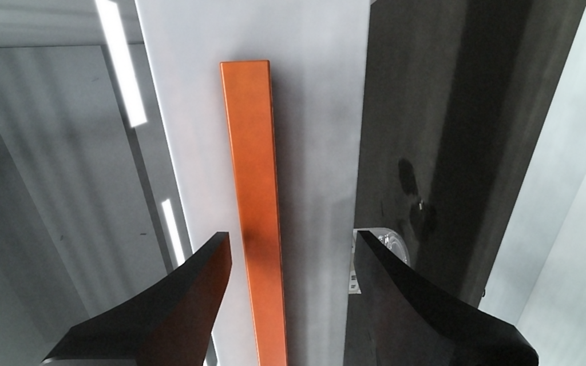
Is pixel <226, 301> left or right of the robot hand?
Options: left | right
left
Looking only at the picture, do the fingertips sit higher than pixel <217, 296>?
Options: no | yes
yes
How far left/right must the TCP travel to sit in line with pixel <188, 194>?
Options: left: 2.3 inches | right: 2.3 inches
left: 2.3 inches
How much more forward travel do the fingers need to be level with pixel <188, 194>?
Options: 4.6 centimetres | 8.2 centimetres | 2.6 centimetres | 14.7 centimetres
2.6 centimetres
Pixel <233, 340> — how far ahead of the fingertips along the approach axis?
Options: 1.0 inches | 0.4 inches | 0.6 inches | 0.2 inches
1.0 inches
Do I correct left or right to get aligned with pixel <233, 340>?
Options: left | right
left
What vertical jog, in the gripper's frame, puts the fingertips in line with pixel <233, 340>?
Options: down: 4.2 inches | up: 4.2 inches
down: 4.2 inches
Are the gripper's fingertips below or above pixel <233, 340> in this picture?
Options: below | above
above
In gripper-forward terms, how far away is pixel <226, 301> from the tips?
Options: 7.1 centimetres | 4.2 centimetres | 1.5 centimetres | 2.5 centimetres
2.5 centimetres
